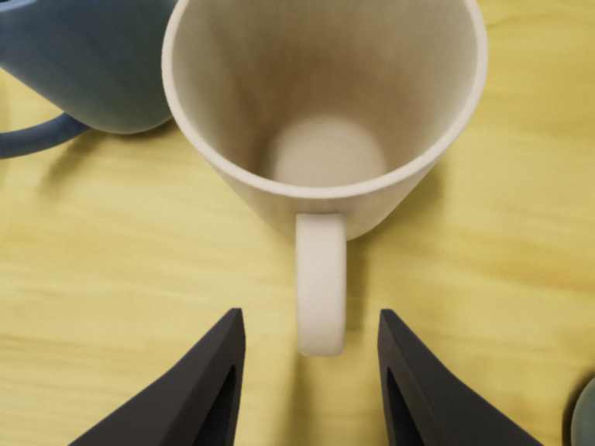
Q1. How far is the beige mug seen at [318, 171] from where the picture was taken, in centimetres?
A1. about 20.3 centimetres

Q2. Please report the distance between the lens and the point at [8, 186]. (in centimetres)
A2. about 21.7 centimetres

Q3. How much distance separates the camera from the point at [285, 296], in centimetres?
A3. about 19.2 centimetres

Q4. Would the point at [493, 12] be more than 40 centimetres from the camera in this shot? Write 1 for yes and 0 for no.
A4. 0

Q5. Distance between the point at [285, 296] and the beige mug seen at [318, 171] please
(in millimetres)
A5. about 64 millimetres

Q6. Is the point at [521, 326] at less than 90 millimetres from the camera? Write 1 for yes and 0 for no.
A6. 0

